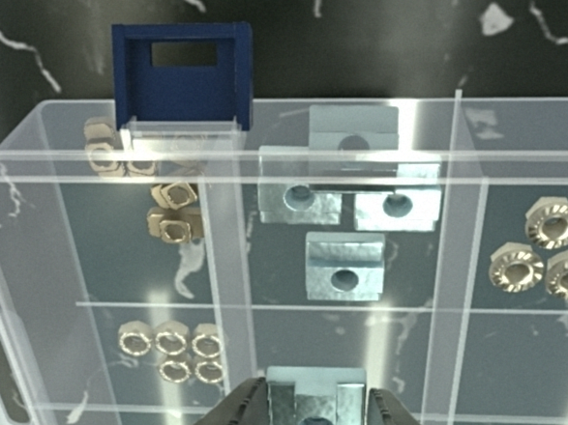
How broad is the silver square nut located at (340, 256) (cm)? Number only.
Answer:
2.0
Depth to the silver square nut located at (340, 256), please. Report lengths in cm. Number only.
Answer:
18.0
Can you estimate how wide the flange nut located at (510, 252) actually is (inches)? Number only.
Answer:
0.5
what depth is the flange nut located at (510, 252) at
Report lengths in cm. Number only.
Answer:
17.4
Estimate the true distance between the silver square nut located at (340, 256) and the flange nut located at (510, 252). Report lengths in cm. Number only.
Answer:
4.2
